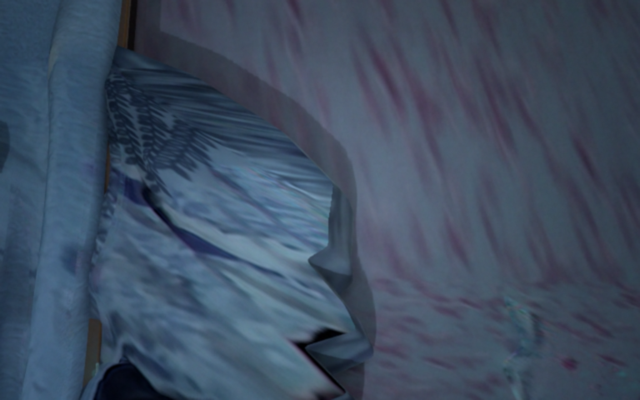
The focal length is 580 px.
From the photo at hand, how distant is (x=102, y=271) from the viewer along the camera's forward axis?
59.7cm

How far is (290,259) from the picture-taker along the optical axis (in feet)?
2.118

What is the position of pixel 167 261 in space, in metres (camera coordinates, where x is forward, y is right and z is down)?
(0.617, -0.164, 0.066)

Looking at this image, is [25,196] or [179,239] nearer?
[179,239]

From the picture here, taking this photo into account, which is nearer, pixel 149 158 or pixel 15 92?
pixel 149 158

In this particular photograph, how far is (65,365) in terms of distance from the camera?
55.4 centimetres

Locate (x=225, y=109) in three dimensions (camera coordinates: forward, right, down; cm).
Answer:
(70.1, -11.5, -11.0)

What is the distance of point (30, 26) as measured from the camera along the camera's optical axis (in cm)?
77.1

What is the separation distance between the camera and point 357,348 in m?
0.685

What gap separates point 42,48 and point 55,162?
0.791ft

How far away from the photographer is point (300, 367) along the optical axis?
62.3cm

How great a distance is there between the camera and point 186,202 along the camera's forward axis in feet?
2.055

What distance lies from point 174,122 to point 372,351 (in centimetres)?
36.4

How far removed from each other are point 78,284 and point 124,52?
0.291 m

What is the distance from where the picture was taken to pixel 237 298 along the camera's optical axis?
618 mm

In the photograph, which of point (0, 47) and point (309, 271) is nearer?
point (309, 271)

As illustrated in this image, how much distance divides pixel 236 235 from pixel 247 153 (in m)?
0.105

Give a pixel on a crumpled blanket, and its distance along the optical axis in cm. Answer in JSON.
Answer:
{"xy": [205, 289], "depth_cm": 61.2}

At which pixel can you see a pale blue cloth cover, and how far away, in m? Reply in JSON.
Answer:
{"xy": [70, 113], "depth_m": 0.627}
